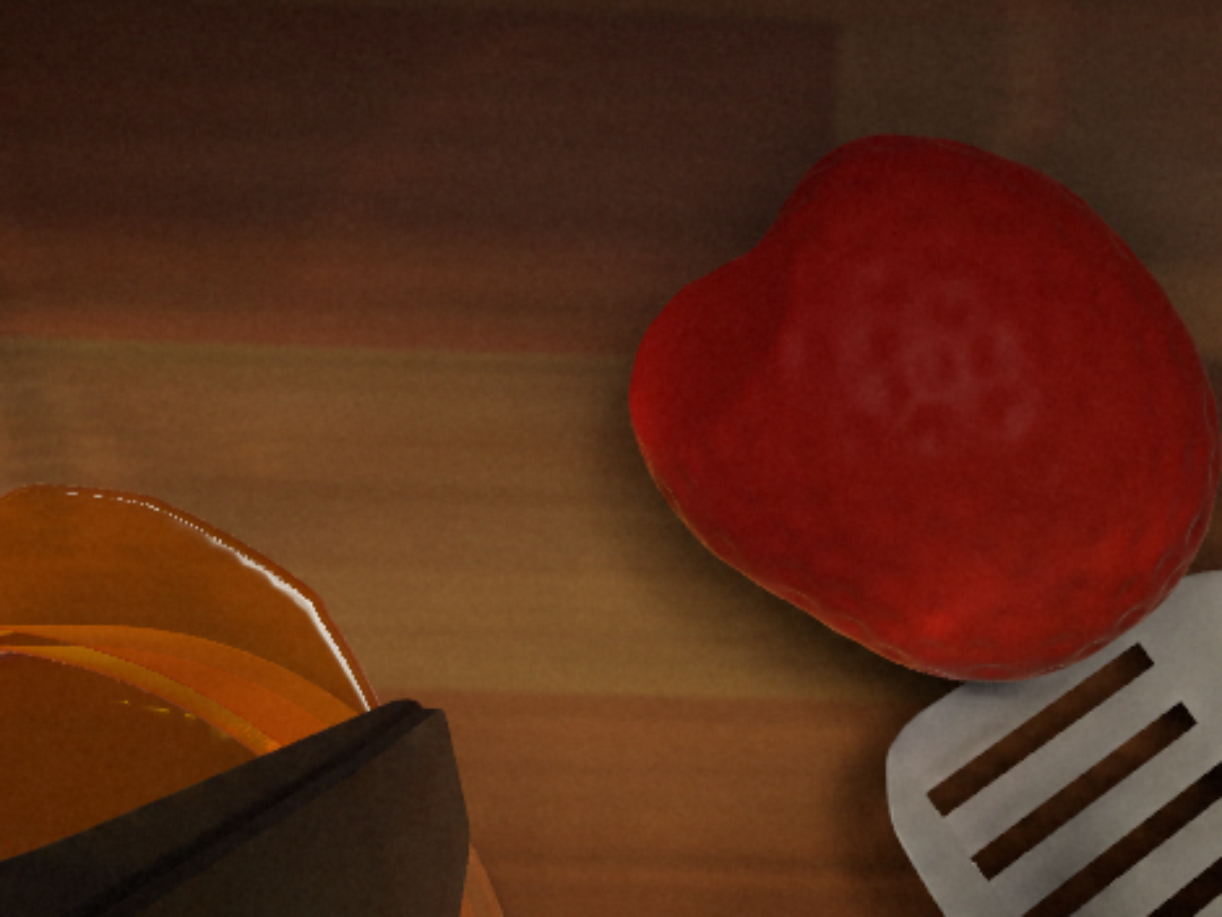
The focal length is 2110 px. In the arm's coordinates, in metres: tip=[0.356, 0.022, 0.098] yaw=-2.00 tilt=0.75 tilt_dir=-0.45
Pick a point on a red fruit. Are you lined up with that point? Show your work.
Red fruit: at (941, 472)
Spot straight below the gripper: (910, 660)
Offset right in the image ≈ 0.002 m
Offset up in the image ≈ 0.015 m
Image right, in the arm's axes = (cos(yaw), sin(yaw)) = (cos(-2.00), sin(-2.00)) = (-0.416, -0.909)
Image up, in the arm's axes = (-sin(yaw), cos(yaw)) = (0.909, -0.416)
Move = offset right × image right + offset up × image up = 0.002 × (-0.416, -0.909) + 0.015 × (0.909, -0.416) = (0.013, -0.008) m
Goal = tip + move = (0.356, 0.022) + (0.013, -0.008) = (0.369, 0.014) m
Length of the move = √(0.013² + (-0.008)²) = 0.015 m
Lined up (within 0.02 m)? 0.015 < 0.02, so yes
